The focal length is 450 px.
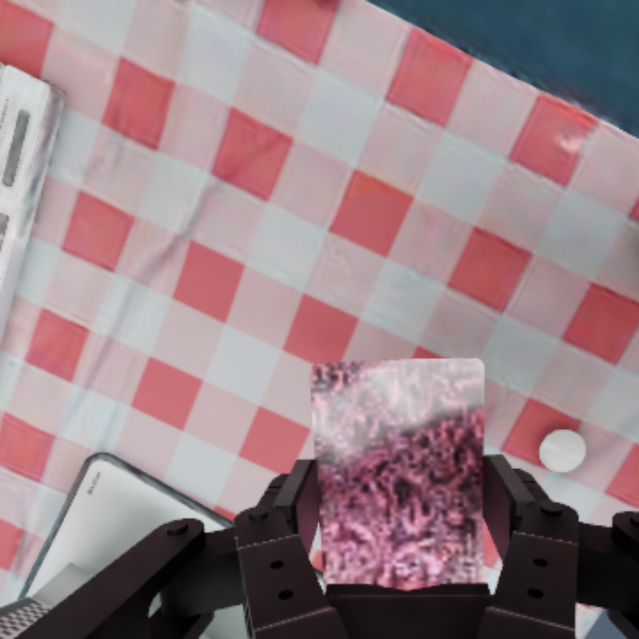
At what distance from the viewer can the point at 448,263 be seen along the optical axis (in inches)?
10.97

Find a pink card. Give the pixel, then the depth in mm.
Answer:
(382,437), 145 mm

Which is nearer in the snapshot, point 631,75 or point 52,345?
point 631,75

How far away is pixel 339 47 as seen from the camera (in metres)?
0.284

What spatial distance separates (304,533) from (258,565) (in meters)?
0.046

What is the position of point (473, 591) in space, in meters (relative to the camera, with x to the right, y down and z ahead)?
(0.030, 0.052, 0.073)

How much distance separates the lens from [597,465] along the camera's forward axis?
0.876 feet

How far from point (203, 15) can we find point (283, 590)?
318 millimetres

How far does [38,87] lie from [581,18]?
0.313 metres

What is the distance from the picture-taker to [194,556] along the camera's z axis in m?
0.099

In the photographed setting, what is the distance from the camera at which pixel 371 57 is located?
0.281 metres

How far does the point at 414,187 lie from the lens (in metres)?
0.280

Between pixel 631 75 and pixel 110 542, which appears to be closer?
pixel 631 75

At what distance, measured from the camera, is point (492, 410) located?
278 mm

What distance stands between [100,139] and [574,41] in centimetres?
28.7

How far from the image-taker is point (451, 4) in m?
0.273

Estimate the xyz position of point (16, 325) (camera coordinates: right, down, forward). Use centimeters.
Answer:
(-19.7, 1.3, 33.0)
